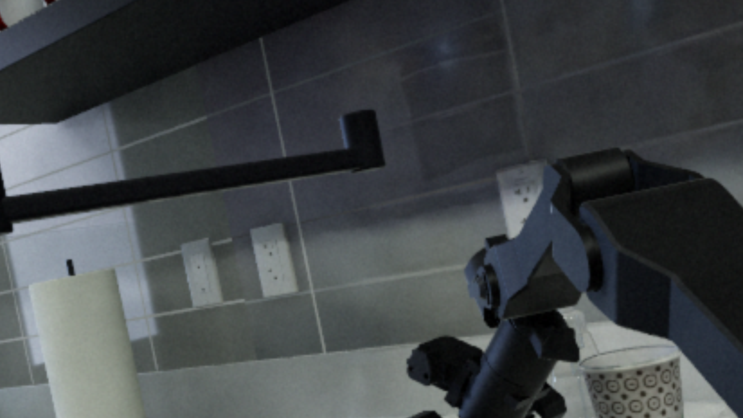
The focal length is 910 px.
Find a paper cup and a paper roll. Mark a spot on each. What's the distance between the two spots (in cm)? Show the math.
Paper cup: at (626, 411), depth ≈ 78.0 cm
Paper roll: at (72, 343), depth ≈ 152.6 cm
Gap in the image plane ≈ 66.9 cm
Depth gap = 152.6 - 78.0 = 74.6 cm
Total distance = sqrt(gap in the image plane^2 + depth gap^2) = sqrt(66.9^2 + 74.6^2) = 100.2 cm
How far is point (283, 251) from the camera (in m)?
1.440
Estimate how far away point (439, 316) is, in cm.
129.1
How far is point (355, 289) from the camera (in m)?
1.374
